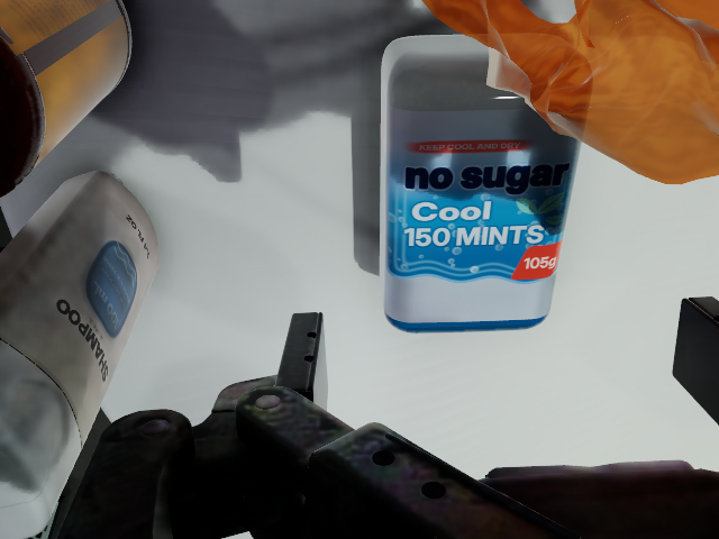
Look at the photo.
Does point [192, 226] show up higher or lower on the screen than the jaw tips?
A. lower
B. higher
B
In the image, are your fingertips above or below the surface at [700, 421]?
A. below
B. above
B
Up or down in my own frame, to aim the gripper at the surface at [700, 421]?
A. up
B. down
B
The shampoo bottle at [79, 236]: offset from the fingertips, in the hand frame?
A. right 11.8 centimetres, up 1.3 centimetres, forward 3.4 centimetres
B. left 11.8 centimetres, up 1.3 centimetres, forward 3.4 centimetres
B
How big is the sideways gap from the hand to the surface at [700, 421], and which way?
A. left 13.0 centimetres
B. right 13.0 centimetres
B
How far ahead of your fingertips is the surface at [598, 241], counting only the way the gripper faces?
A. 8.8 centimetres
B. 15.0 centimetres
A
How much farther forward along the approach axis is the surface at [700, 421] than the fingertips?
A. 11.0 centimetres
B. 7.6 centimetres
A
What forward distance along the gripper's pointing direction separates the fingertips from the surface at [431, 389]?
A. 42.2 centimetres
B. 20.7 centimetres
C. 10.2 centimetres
C
